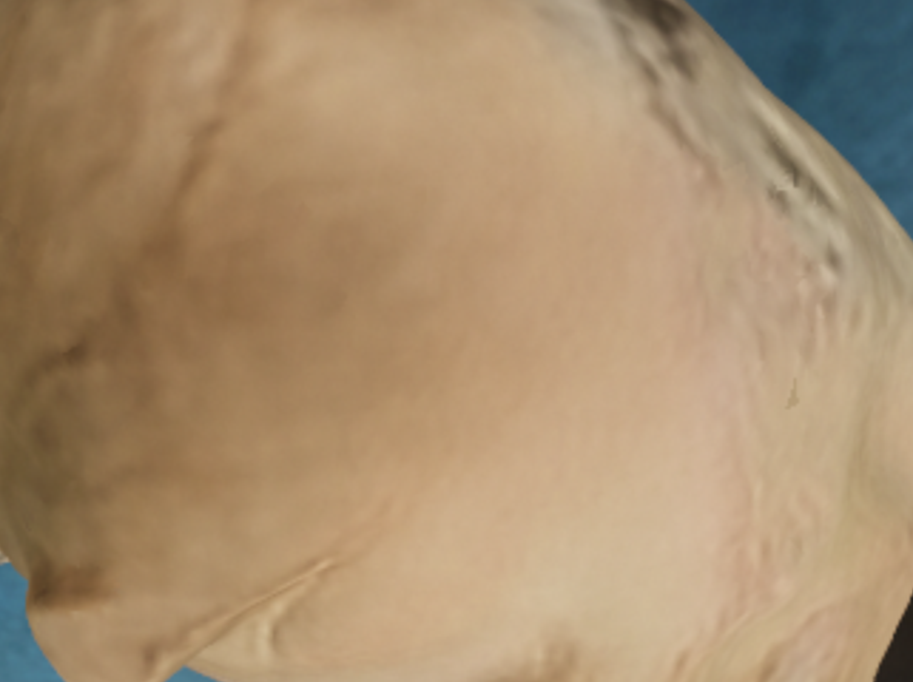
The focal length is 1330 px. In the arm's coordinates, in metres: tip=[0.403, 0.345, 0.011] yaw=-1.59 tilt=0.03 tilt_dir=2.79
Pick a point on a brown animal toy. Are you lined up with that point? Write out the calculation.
Brown animal toy: pixel (152, 328)
Going straight down, the gripper lands at: (265, 41)
Offset right in the picture ~ -0.013 m
Offset up in the picture ~ -0.023 m
Picture right, in the arm's axes = (cos(yaw), sin(yaw)) = (cos(-1.59), sin(-1.59)) = (-0.019, -1.000)
Picture up, in the arm's axes = (-sin(yaw), cos(yaw)) = (1.000, -0.019)
Move = offset right * picture right + offset up * picture up = -0.013 * (-0.019, -1.000) + (-0.023) * (1.000, -0.019) = (-0.023, 0.013) m
Target = tip + move = (0.403, 0.345) + (-0.023, 0.013) = (0.380, 0.358) m
Length of the move = sqrt((-0.023)**2 + 0.013**2) = 0.026 m
Lined up (within 0.02 m)? 0.026 >= 0.02, so no
